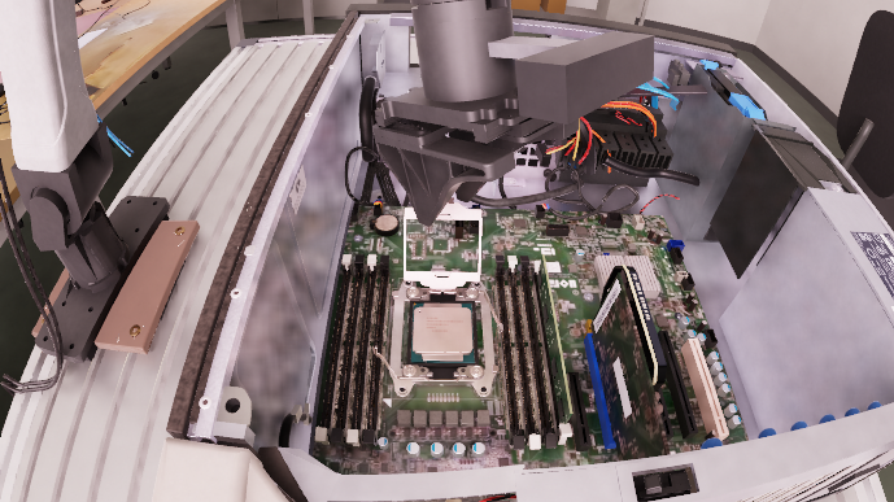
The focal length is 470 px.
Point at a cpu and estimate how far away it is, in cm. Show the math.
Position in the image: (437, 344)
Endpoints: (412, 333), (473, 333)
Span in the image = 473 − 412 = 61 px
True span ≈ 4.5 cm
Depth = focal length × true span ÷ span in the image = 470 × 4.5 ÷ 61 = 34.7 cm
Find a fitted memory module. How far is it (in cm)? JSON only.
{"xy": [543, 279], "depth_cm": 36.1}
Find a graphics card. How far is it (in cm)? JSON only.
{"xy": [636, 411], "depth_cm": 26.2}
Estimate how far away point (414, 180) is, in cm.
31.4
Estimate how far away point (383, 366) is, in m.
0.318
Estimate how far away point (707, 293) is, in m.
0.413
